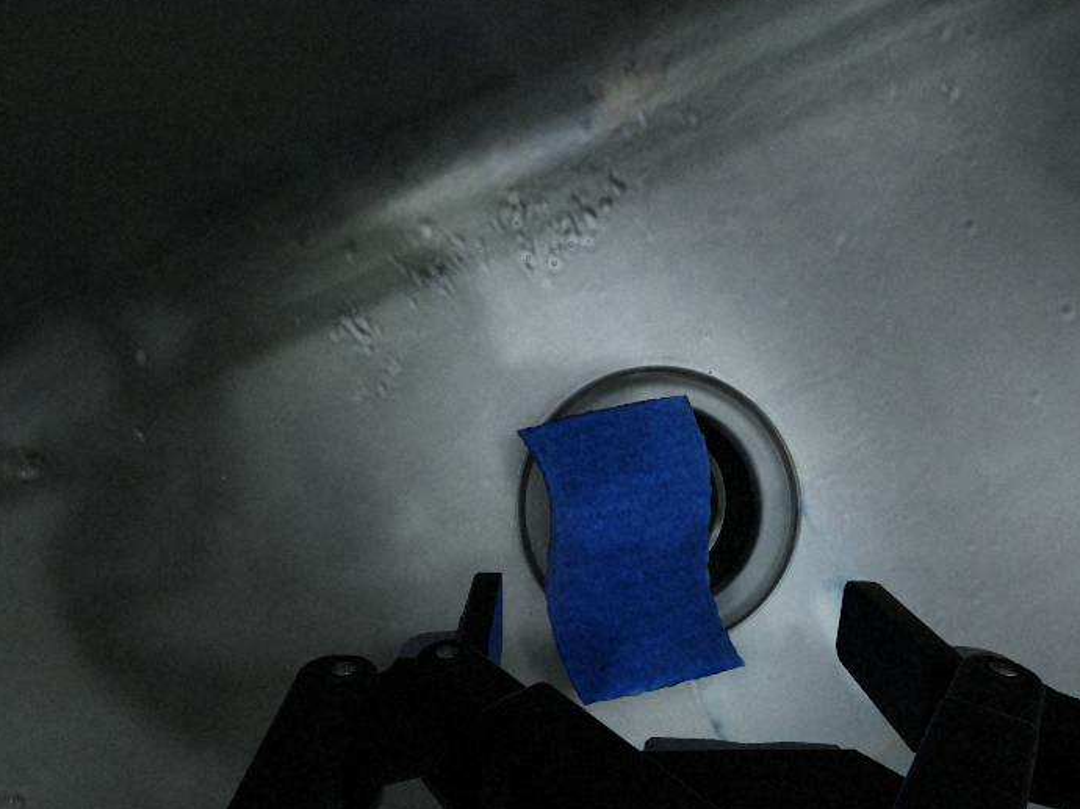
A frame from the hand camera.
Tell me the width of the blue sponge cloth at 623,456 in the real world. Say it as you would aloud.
sixty-four millimetres
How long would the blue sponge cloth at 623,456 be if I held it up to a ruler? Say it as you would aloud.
one hundred twelve millimetres
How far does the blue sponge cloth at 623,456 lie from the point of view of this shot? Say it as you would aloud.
two hundred forty-two millimetres
